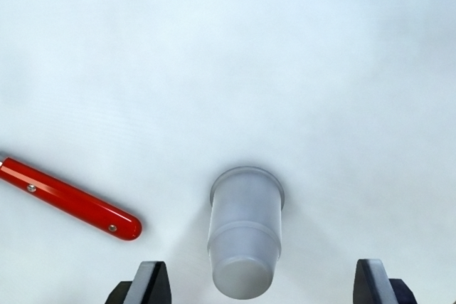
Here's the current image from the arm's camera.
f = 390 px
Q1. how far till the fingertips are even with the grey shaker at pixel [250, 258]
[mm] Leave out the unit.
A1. 42

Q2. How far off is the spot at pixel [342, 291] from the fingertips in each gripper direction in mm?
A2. right: 54, down: 128, forward: 116

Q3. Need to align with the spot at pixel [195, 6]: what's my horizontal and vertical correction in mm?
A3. left: 35, up: 69

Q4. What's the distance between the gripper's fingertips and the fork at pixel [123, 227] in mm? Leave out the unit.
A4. 145

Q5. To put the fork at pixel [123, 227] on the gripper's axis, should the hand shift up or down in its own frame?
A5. down

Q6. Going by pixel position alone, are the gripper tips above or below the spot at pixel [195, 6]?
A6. Below

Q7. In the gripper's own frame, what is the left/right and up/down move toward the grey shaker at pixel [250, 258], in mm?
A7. left: 7, down: 31

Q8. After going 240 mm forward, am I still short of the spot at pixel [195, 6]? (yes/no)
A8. No

